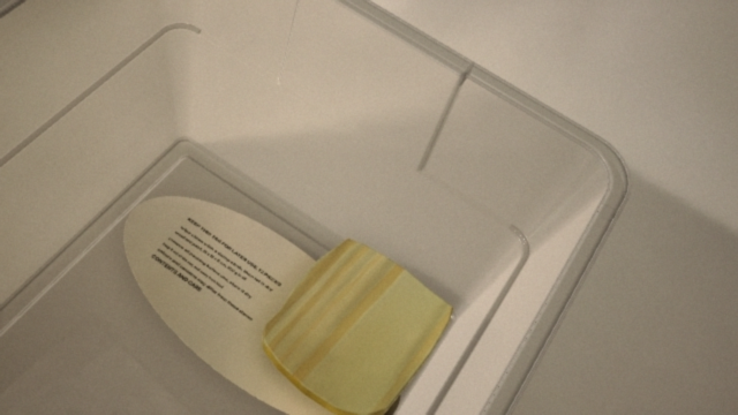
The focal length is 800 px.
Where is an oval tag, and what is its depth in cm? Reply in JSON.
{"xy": [183, 262], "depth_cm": 33.7}
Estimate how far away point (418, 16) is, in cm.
44.8
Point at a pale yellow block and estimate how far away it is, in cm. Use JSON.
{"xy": [334, 337], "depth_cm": 32.2}
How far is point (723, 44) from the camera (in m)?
0.480
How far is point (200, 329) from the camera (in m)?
0.323
